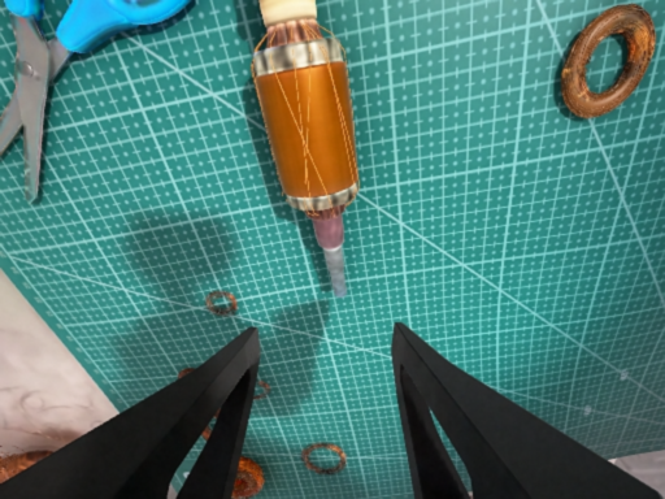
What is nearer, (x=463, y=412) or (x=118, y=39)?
(x=463, y=412)

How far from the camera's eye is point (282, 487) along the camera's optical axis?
0.831 feet

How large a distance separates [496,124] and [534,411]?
0.650 feet

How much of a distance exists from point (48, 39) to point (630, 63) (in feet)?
0.736

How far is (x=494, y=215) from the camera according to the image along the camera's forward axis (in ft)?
0.498

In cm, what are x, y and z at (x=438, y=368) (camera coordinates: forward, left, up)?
(7.6, -2.6, -2.9)

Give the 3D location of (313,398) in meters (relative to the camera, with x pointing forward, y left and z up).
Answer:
(0.212, 0.013, -0.102)

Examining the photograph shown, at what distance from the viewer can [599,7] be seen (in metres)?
0.113

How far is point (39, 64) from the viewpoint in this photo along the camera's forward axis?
0.118 meters

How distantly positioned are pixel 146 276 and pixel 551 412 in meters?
0.278

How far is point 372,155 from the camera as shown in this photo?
13.9cm

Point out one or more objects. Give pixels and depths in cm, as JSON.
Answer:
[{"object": "copper wire coil", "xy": [581, 51], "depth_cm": 11.5}, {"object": "blue scissors", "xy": [100, 20], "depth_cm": 10.9}, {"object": "copper wound motor rotor", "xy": [295, 48], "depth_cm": 9.3}]

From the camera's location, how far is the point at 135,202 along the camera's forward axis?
0.484 ft

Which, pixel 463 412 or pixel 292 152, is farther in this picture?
pixel 292 152

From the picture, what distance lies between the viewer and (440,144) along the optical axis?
136 mm

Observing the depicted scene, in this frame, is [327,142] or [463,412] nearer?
[463,412]

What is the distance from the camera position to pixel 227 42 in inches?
4.64

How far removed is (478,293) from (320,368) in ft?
0.356
